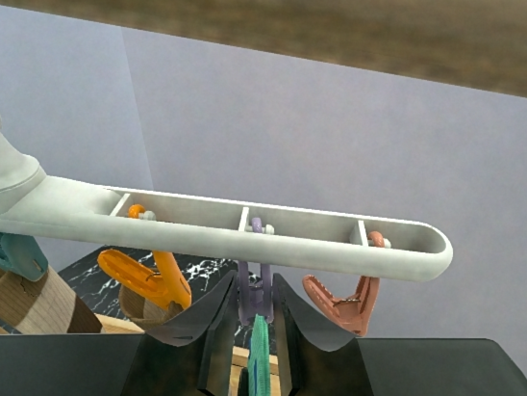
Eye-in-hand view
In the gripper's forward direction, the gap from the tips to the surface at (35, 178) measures 0.5 cm.
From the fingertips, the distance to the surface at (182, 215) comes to 4.9 cm.
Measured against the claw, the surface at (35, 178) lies left.
